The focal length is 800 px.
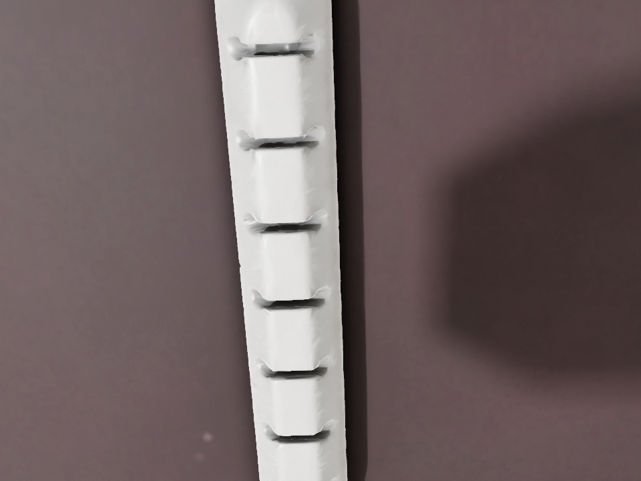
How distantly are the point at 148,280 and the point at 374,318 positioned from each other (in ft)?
0.15

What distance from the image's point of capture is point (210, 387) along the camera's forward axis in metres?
0.17

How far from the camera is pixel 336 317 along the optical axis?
151mm

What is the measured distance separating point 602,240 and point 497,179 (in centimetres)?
2.5

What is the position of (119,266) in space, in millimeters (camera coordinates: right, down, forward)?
(-39, 5, 156)

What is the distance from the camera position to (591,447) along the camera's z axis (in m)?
0.17

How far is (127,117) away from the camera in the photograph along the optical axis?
14.3 cm

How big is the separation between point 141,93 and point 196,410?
0.07 m

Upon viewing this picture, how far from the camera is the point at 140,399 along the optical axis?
17.0 cm

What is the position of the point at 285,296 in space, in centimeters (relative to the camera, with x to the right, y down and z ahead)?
(-0.6, 1.0, 14.2)

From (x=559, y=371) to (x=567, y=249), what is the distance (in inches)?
1.13

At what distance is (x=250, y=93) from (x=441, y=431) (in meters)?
0.09

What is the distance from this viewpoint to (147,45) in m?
0.14

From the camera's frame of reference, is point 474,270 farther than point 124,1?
Yes

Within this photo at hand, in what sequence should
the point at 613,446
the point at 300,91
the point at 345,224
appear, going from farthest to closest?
the point at 613,446, the point at 345,224, the point at 300,91

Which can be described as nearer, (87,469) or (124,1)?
(124,1)

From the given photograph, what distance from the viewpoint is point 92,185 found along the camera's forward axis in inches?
5.85

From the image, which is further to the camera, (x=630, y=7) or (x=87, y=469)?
(x=87, y=469)

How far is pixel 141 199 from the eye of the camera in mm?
150

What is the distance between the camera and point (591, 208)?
150mm

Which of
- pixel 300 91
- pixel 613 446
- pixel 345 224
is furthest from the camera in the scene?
pixel 613 446

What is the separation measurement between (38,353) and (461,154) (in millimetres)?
95

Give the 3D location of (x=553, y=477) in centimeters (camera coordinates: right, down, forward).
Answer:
(5.2, 5.3, 17.9)
